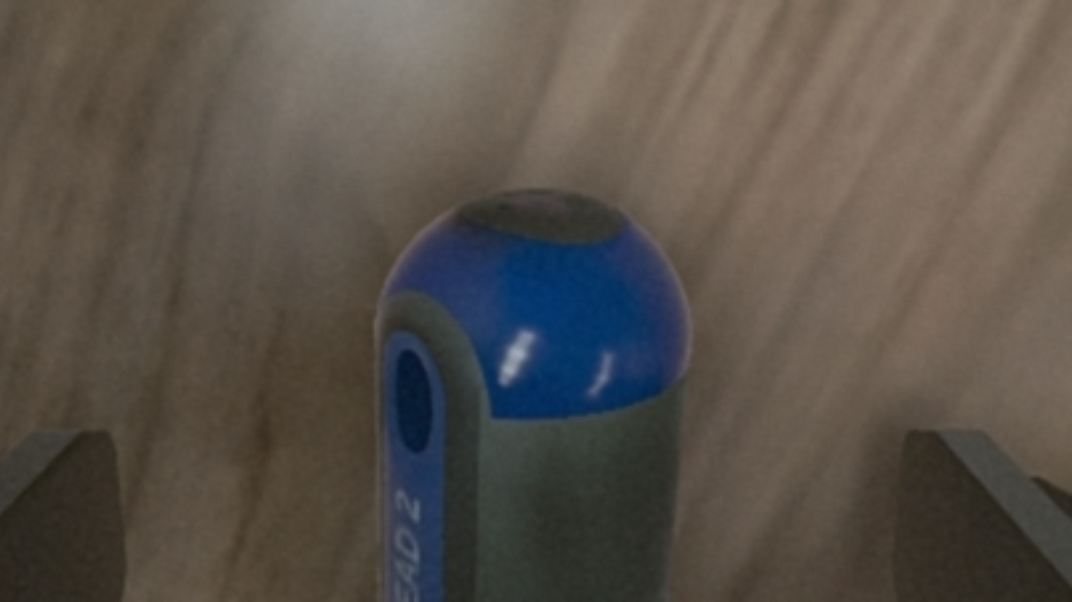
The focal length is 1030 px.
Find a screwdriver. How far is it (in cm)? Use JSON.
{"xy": [561, 560], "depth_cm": 10.0}
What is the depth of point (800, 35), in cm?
12.1
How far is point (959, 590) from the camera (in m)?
0.097
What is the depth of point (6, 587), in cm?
8.8
